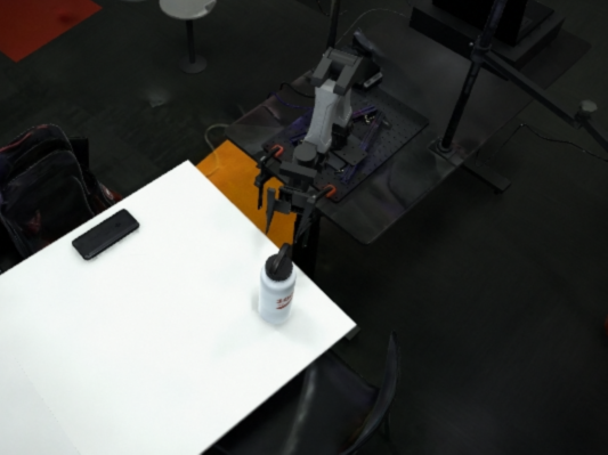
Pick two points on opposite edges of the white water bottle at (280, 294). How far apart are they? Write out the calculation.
Real span ≈ 8.8 cm
Opposite edges: (258, 293), (293, 296)
Span in the image = √((293 − 258)² + (296 − 293)²) = 35 px
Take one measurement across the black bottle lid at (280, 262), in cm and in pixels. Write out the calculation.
Real span ≈ 7.0 cm
Opposite edges: (272, 254), (291, 273)
Span in the image = √((291 − 272)² + (273 − 254)²) = 27 px
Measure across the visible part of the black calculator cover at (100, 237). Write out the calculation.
Real span ≈ 19.0 cm
Opposite edges: (78, 251), (133, 217)
Span in the image = √((133 − 78)² + (251 − 217)²) = 65 px
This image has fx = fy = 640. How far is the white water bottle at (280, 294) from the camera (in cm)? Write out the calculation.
Depth = focal length × real span / span in the image = 640 × 8.8 / 35 = 160.9 cm
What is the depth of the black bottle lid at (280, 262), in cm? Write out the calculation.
Depth = focal length × real span / span in the image = 640 × 7.0 / 27 = 165.9 cm
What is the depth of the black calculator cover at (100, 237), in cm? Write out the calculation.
Depth = focal length × real span / span in the image = 640 × 19.0 / 65 = 187.1 cm
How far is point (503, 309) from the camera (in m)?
2.577
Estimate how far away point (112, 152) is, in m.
3.061
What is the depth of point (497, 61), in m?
1.629
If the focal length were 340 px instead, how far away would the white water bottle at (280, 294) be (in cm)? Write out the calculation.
Depth = focal length × real span / span in the image = 340 × 8.8 / 35 = 85.5 cm
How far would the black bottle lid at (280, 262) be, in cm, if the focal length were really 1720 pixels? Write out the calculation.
Depth = focal length × real span / span in the image = 1720 × 7.0 / 27 = 445.9 cm
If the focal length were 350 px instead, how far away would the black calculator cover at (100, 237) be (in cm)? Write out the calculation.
Depth = focal length × real span / span in the image = 350 × 19.0 / 65 = 102.3 cm
